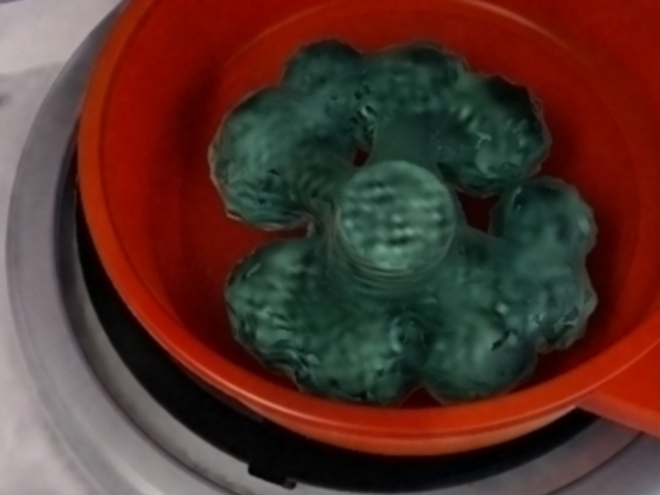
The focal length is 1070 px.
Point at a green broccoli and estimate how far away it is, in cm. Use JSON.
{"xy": [506, 292], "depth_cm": 14.0}
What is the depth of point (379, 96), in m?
0.154
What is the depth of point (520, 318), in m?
0.138
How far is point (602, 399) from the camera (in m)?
0.125
